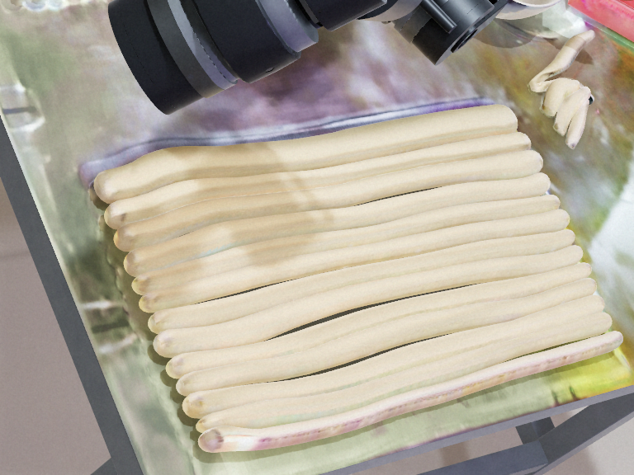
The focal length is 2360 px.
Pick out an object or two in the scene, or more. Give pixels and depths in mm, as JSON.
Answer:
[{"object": "cream curved strips", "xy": [568, 92], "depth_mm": 2588}, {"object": "cream rounded rod", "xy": [206, 402], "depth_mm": 2136}]

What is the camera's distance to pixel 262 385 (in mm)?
2178

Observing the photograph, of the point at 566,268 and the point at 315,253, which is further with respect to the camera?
the point at 566,268

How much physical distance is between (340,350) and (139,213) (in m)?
0.235

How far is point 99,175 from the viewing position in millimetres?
2202

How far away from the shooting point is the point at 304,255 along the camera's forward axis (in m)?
2.285

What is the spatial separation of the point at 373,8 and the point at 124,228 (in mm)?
568

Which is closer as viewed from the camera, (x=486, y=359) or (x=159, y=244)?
(x=159, y=244)

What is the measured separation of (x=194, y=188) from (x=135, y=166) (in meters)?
0.062

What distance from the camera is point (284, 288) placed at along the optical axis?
2245mm

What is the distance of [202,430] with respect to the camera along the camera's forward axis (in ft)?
7.003

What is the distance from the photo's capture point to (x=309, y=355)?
7.309 ft

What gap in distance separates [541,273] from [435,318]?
0.168 meters

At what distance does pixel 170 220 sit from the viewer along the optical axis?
7.248ft

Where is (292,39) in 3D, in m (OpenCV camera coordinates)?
(-0.017, -0.140, 1.673)

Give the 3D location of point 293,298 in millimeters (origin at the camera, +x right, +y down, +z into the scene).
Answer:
(-22, 59, 2251)

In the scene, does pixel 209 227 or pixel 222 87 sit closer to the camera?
pixel 222 87

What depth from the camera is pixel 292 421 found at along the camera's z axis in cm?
218.8
